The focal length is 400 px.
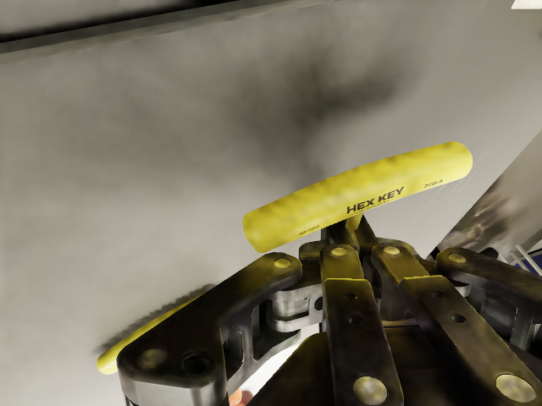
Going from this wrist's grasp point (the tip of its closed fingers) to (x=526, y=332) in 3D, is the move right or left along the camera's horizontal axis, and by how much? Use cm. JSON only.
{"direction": "right", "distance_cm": 3.9}

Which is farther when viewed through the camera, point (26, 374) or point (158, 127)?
point (26, 374)

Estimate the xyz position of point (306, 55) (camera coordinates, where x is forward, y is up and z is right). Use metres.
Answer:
(0.118, 0.044, 0.011)

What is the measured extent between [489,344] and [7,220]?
0.13m

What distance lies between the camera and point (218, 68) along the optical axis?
110 millimetres

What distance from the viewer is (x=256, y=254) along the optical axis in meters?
0.20

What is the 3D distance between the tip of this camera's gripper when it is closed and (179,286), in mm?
85

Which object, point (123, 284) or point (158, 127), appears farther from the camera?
point (123, 284)

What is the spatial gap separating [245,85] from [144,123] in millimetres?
31

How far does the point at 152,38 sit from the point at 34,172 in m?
0.05

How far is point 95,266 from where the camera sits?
15.9 cm

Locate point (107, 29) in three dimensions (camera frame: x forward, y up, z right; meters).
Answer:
(0.087, 0.038, -0.035)

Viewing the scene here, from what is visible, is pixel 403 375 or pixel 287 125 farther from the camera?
pixel 287 125

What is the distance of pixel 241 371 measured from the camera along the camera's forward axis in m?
0.11

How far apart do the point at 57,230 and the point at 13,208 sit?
0.02 m

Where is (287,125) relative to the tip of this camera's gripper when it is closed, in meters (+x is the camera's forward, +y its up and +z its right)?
(-0.033, 0.037, -0.023)

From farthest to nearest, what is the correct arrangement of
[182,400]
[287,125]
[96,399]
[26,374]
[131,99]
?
[96,399] → [26,374] → [287,125] → [131,99] → [182,400]

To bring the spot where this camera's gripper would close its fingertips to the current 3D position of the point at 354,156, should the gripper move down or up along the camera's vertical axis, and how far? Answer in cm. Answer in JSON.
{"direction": "up", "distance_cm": 3.0}

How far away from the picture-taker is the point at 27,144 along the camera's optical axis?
106 mm

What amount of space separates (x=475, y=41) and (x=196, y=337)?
136 mm

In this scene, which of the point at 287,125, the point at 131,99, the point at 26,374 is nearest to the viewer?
the point at 131,99

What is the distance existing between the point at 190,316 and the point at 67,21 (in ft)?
0.24

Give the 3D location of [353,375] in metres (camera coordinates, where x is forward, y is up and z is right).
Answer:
(0.074, -0.032, 0.015)

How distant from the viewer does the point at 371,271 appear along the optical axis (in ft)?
0.42

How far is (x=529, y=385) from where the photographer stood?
0.233 ft

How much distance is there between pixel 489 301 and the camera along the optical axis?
0.388 ft

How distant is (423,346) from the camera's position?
0.295ft
